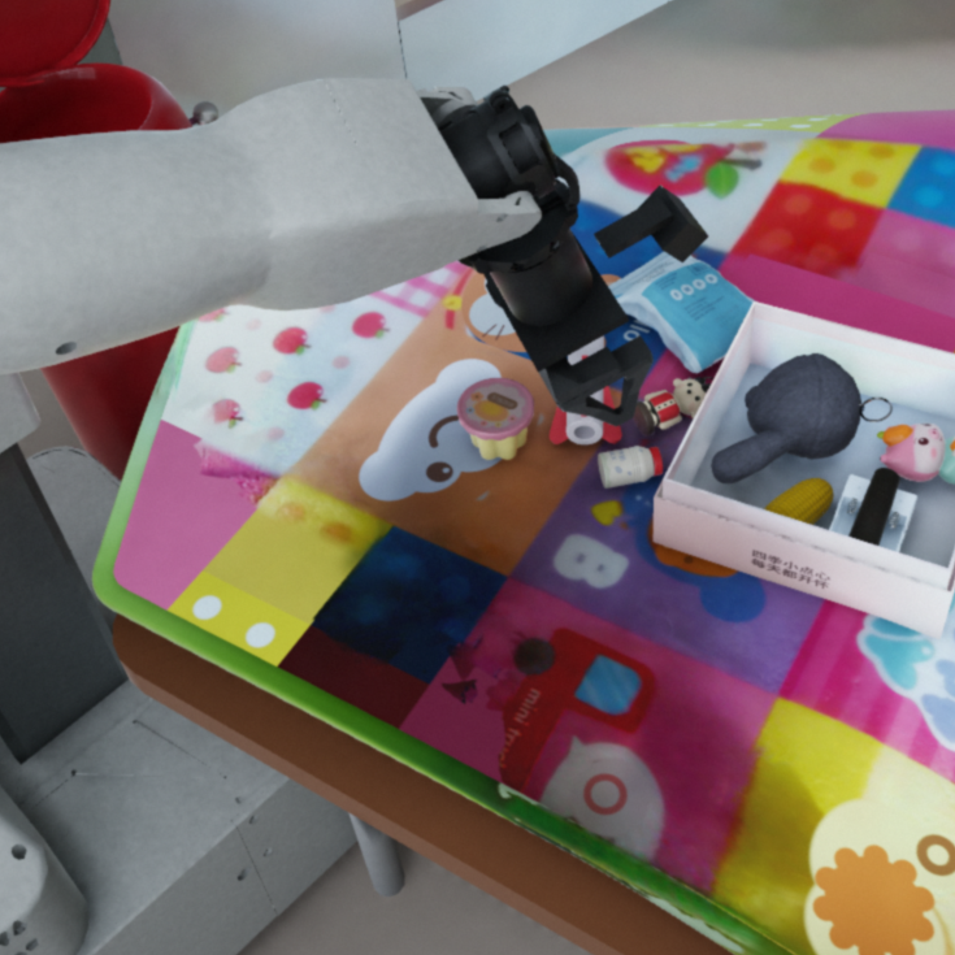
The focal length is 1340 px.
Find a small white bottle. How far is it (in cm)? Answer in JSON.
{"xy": [616, 473], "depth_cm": 97.2}
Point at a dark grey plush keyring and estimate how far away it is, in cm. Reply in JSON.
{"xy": [820, 413], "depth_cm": 93.7}
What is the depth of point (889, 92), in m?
2.167
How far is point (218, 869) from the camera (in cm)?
113.8
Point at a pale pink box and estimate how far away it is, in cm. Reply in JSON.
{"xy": [746, 543], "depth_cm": 90.3}
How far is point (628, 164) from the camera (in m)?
1.250
